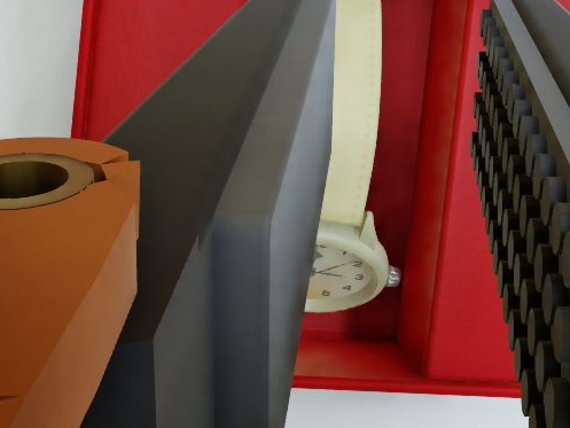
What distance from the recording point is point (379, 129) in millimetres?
221

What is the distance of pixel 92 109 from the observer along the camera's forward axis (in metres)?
0.184

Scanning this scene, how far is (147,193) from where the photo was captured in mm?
52

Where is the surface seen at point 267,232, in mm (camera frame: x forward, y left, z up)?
(51, 1, -1)

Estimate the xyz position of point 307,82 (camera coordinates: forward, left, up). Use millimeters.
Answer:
(74, -2, 10)

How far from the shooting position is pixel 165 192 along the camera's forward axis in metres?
0.052

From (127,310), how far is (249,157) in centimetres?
2.1

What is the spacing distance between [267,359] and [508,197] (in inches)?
1.37

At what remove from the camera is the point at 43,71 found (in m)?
0.221

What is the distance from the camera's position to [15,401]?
0.028 metres

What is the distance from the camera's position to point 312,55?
8.0 centimetres

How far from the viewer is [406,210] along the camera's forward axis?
0.223 meters

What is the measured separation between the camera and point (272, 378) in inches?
2.24

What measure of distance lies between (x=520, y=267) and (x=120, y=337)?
39 mm

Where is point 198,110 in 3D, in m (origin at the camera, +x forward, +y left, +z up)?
(0.064, 0.006, 0.007)

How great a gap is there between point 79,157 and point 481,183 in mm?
62
